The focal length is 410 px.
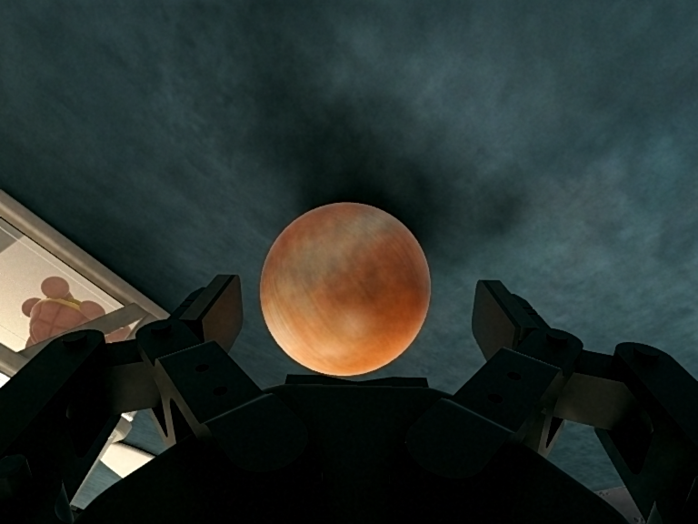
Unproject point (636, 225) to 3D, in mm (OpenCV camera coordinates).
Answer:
(100, -13, 141)

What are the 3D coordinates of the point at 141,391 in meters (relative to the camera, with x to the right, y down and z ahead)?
(-0.052, 0.033, 0.102)

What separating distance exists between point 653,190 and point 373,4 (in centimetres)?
10.6

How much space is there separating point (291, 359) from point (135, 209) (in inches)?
4.85

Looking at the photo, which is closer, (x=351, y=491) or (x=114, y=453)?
(x=351, y=491)

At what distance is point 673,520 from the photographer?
0.065m

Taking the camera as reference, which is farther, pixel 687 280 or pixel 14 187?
pixel 14 187

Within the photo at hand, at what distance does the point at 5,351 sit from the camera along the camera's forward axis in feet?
0.620

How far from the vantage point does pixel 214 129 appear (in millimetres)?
159

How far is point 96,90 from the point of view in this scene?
0.160 metres

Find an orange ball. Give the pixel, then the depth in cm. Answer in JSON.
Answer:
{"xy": [358, 287], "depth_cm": 12.0}

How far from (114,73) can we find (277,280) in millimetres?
104

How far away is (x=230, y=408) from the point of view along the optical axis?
0.070 metres

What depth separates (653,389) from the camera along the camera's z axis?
0.276 ft

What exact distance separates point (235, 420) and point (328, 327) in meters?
0.059

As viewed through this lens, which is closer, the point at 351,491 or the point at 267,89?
the point at 351,491

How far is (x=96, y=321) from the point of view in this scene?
22.2 cm

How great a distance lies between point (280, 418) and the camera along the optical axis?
2.54 inches
